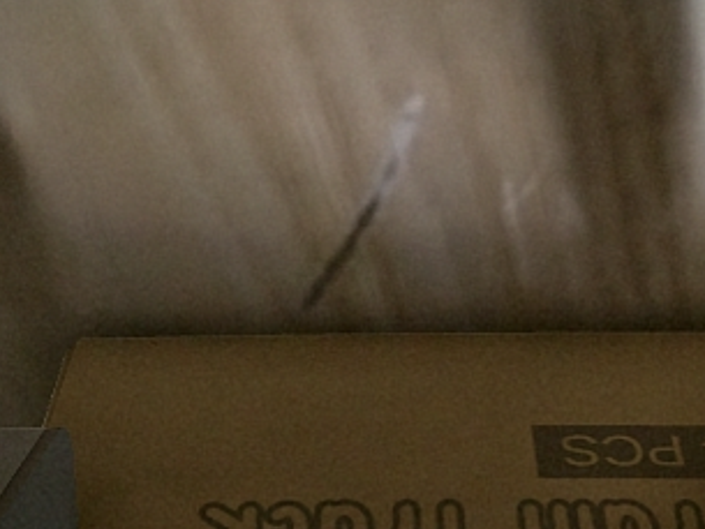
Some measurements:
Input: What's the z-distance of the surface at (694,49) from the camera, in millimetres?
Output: 161 millimetres
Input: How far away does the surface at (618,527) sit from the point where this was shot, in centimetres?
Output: 16.0 centimetres
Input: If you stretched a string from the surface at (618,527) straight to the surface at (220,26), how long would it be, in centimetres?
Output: 7.4 centimetres
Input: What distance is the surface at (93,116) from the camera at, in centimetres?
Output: 16.9 centimetres
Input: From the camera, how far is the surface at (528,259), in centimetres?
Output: 18.2 centimetres
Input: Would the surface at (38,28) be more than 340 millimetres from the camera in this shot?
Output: no
